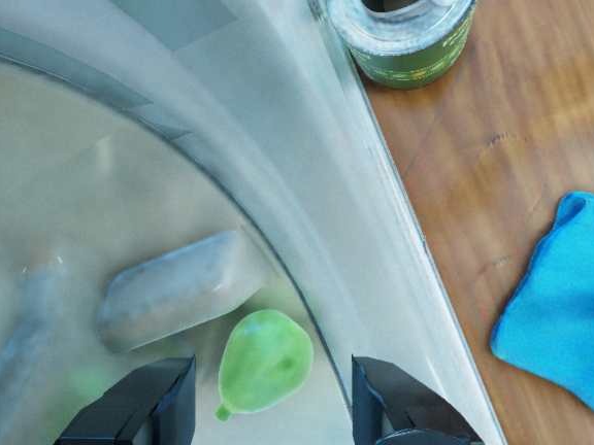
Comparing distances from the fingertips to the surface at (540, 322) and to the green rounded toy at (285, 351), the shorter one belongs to the green rounded toy at (285, 351).
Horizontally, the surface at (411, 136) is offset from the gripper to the right.
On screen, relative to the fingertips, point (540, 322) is higher.
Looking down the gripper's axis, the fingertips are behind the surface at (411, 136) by 12.4cm.
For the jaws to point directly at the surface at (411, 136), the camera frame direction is up.
